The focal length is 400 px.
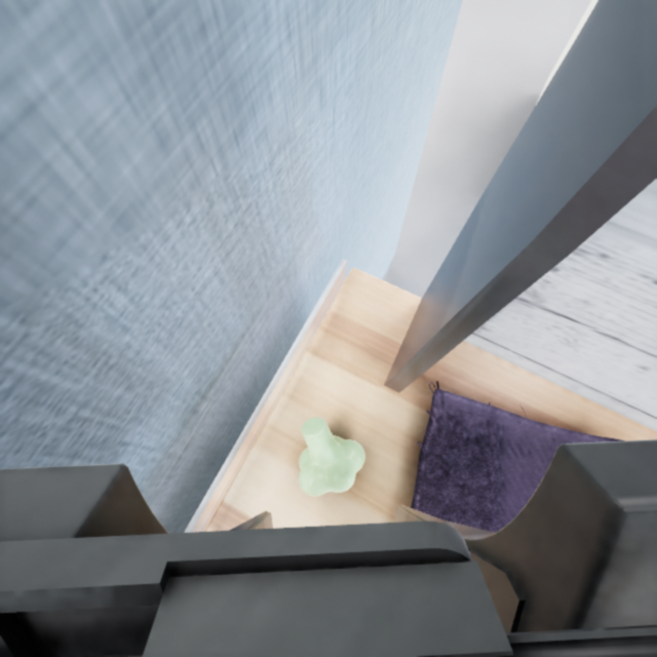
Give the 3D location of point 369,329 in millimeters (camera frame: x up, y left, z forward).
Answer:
(0, -24, 236)

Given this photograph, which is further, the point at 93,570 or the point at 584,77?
the point at 584,77

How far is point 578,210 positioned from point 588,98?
25 millimetres

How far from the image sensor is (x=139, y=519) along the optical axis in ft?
0.17

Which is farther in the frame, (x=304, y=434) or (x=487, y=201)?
(x=304, y=434)

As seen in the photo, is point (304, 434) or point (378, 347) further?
point (378, 347)

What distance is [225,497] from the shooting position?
204 mm

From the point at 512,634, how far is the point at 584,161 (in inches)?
2.64

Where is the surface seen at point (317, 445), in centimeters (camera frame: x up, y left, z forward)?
(-5.3, 0.5, 18.2)

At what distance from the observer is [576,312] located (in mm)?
163

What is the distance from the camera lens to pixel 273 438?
0.702ft

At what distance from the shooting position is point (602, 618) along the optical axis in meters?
0.05

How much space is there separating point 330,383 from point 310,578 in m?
0.19

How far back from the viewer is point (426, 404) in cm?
22.1

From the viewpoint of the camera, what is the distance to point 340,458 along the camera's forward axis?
0.19m

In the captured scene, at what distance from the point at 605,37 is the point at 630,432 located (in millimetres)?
212

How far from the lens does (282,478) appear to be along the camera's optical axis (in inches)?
8.16
